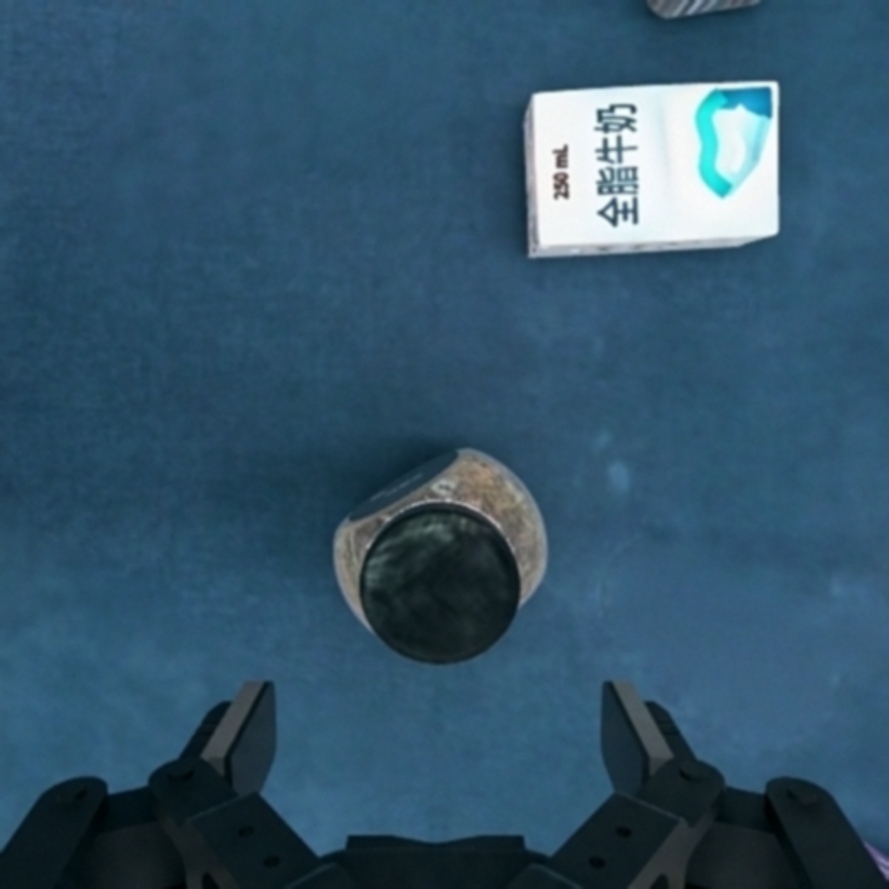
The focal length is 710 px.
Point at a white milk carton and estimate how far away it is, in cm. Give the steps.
Location: (660, 146)
Edges: (526, 175), (777, 161)
Size in the image = √((777 - 526)² + (175 - 161)²) = 251 px
True size ≈ 10.7 cm
Depth = focal length × true size / size in the image = 710 × 10.7 / 251 = 30.3 cm
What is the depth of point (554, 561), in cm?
37.1
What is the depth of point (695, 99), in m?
0.30
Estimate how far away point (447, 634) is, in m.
0.28
